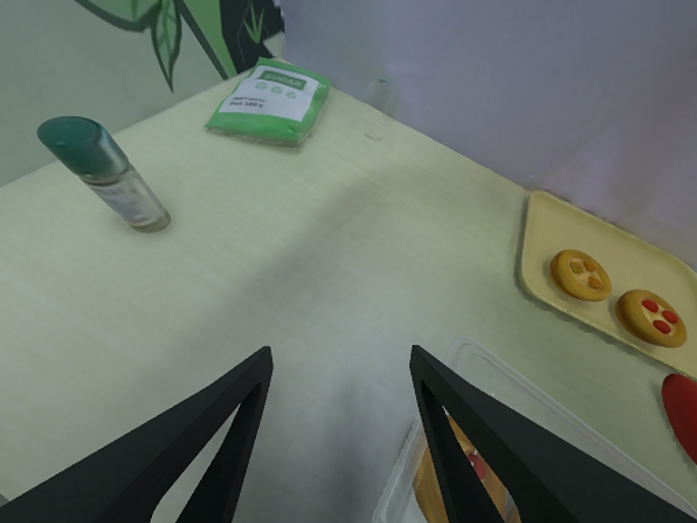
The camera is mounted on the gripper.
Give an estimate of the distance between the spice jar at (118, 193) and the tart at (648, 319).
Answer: 0.583 m
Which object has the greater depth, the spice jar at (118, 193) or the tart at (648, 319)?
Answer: the tart
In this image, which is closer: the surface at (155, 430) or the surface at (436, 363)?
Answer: the surface at (155, 430)
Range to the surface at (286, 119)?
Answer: 0.305 m
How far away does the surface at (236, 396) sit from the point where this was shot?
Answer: 0.069 m
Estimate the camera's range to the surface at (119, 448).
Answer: 0.043 m
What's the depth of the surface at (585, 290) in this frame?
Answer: 0.262 m
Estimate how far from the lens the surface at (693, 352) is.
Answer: 0.288 m
